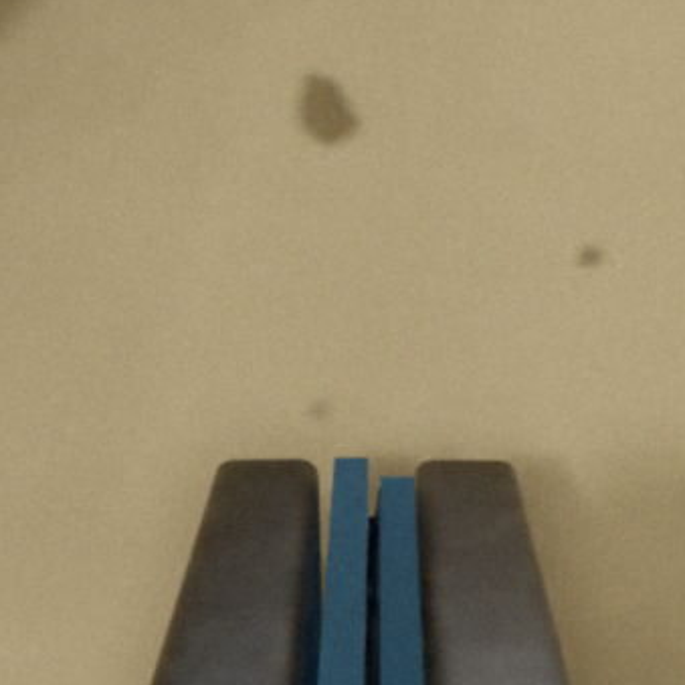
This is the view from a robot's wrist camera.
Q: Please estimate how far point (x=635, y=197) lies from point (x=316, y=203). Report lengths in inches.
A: 1.2
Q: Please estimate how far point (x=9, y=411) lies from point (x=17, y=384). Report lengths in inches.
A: 0.1
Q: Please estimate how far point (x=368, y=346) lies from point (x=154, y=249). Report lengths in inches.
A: 0.9
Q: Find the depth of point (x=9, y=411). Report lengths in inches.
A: 4.6
